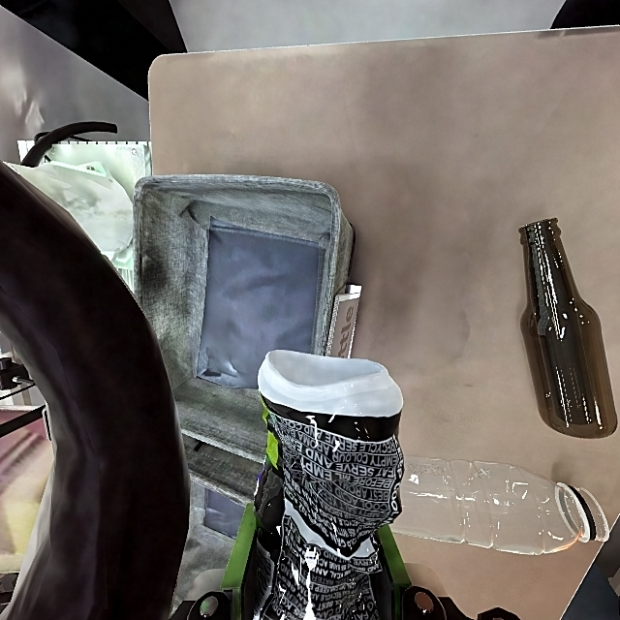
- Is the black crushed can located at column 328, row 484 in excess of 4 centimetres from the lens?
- yes
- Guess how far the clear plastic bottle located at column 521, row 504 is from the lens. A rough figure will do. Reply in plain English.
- The clear plastic bottle located at column 521, row 504 sits about 24 centimetres away.
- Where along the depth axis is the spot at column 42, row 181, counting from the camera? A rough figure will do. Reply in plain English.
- I'd estimate 36 centimetres.
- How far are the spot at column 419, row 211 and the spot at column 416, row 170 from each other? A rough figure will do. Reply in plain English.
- Best guess: 4 centimetres.
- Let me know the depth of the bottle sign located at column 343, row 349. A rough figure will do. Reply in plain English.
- Estimated at 28 centimetres.
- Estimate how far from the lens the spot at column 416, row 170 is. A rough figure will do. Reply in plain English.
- I'd say 25 centimetres.
